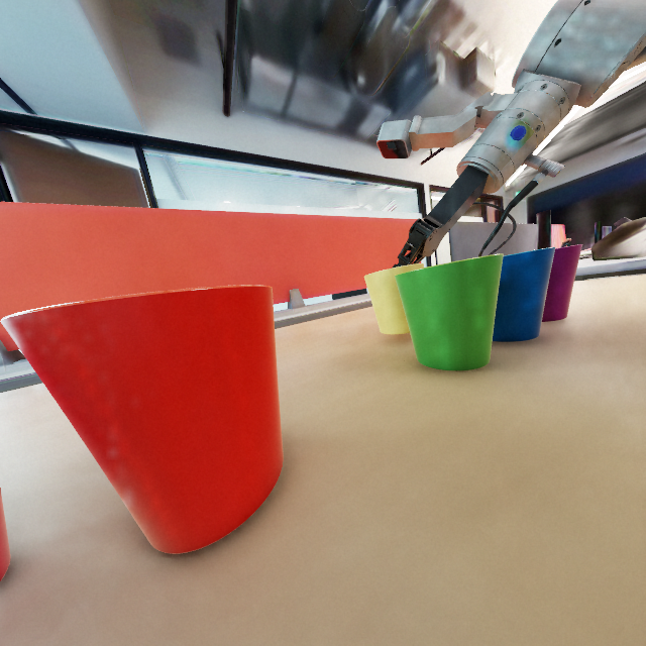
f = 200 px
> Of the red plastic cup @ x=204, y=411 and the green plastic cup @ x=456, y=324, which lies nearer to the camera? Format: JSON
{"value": "red plastic cup"}
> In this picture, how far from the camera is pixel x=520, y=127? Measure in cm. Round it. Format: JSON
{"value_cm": 19}
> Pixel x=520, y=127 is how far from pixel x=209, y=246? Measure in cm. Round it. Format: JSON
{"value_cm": 65}
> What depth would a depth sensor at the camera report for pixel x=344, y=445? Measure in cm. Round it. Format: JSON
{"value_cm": 10}
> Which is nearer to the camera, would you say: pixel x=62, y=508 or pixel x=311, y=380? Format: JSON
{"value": "pixel x=62, y=508"}
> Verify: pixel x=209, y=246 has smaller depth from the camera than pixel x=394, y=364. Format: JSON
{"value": false}
